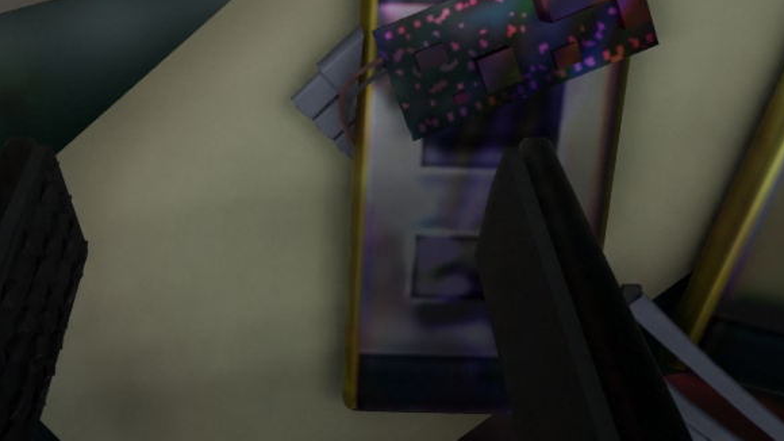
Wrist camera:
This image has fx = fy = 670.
Determine how far the end effector tips are from the surface at (395,226). Measure in centimeters.
=> 5.2 cm
Identify whether the surface at (415,164) is left or right of the gripper in the image.
=> Right
left or right of the jaws: the surface at (234,264)
=> Left
How far ahead, along the approach direction, is the surface at (415,164) from the gripper fingers? Measure in centimeters.
=> 3.4 cm
